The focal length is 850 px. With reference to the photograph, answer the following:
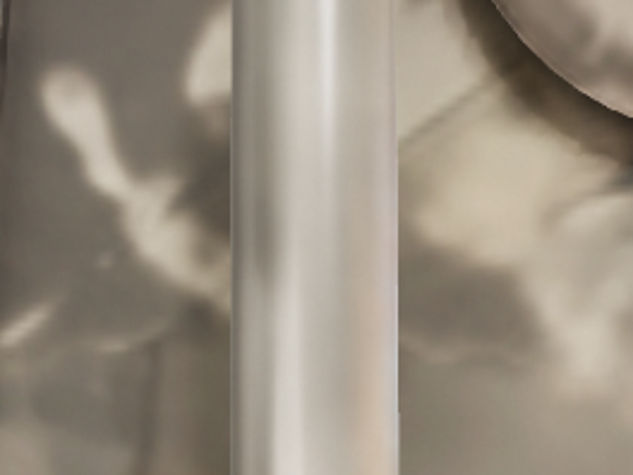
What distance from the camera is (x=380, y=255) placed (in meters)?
0.064

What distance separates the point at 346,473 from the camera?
0.220 ft

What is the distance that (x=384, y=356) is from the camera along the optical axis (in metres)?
0.067

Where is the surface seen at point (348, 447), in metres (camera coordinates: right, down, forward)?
(0.002, 0.016, 0.066)

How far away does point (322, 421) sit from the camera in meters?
0.065

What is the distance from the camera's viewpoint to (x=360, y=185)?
0.200 feet

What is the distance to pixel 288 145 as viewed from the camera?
59mm

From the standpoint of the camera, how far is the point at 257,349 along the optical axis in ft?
0.214

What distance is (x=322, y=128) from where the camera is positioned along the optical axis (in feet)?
0.193

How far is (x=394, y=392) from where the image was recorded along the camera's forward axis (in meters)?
0.069
